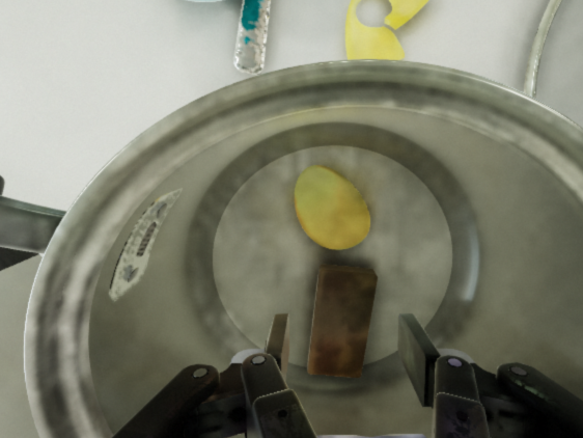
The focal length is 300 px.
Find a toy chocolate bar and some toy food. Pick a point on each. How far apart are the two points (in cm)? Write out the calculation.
Toy chocolate bar: at (341, 309), depth ≈ 17.1 cm
Toy food: at (322, 195), depth ≈ 15.7 cm
Difference in the image plane ≈ 6.4 cm
Depth difference = 17.1 − 15.7 = 1.4 cm
Total distance = √(difference in the image plane² + depth difference²) = √(6.4² + 1.4²) = 6.6 cm
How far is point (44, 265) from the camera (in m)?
0.072
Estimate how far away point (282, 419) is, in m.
0.075
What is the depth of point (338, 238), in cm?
16.4
